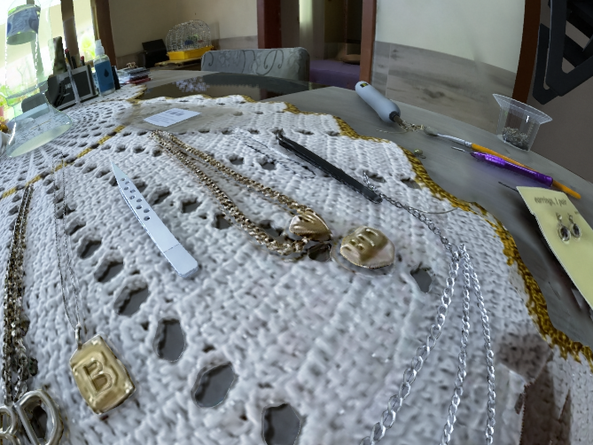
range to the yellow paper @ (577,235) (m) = 0.132
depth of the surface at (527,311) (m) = 0.096
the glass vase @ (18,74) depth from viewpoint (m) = 0.201
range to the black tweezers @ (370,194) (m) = 0.166
